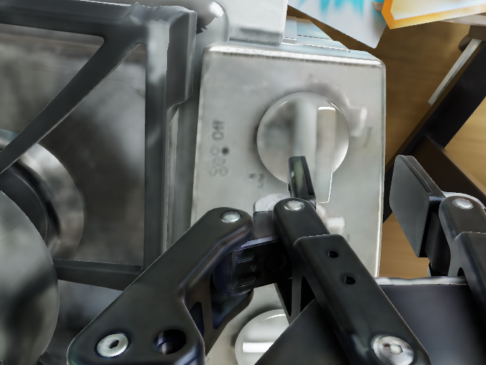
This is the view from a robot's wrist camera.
[request] how far left-right is the point at (132, 234) relative to the hand
A: left 13 cm B: right 13 cm
[reply] A: left 13 cm
[request] how far left-right is the point at (67, 132) relative to the hand
A: left 16 cm B: right 16 cm
[reply] A: left 16 cm
[request] how far left-right is the point at (93, 232) relative to the hand
A: left 15 cm B: right 15 cm
[reply] A: left 15 cm
